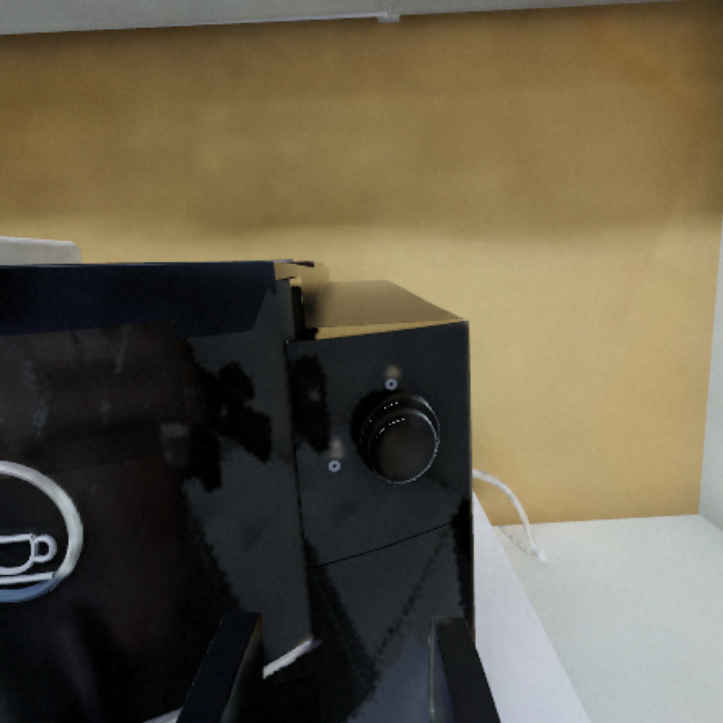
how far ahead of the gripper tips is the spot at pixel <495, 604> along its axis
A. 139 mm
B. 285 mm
B.

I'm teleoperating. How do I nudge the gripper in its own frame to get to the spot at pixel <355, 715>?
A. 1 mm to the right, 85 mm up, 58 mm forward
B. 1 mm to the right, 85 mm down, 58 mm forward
B.

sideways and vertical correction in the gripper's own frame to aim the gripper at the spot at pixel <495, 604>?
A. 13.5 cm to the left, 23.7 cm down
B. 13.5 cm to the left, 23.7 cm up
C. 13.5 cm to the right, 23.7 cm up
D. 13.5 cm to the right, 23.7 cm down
D.

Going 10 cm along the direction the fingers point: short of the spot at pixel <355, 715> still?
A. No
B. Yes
A.

